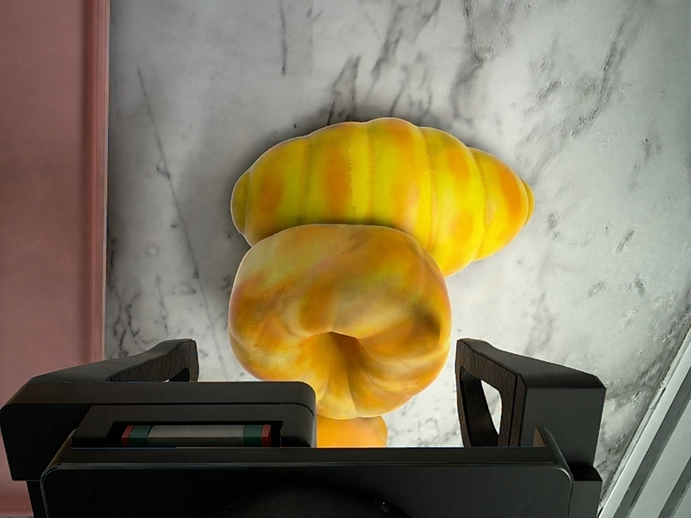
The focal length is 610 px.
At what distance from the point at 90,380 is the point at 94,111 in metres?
0.129

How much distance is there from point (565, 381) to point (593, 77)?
0.179 meters

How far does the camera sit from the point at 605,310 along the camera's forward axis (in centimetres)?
31.3

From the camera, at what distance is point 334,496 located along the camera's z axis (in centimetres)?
11.1

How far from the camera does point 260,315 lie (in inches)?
8.60

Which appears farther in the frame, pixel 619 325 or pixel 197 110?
pixel 619 325

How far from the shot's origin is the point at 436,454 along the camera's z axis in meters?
0.116

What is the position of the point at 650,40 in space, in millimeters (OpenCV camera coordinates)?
(135, -97, 270)

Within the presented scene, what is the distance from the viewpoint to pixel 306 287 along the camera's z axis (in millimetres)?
213

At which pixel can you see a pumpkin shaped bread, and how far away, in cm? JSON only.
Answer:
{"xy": [381, 309], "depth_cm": 21.8}

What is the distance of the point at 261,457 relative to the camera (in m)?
0.115

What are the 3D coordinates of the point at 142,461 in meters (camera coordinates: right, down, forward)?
(-0.038, 0.038, 0.114)

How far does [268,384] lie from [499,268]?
18.4 cm

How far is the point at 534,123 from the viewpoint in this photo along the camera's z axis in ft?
0.899

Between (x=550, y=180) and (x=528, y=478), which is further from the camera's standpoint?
(x=550, y=180)

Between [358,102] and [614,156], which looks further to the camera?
[614,156]

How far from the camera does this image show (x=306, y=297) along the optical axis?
21.3cm

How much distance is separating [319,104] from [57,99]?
10.3 centimetres
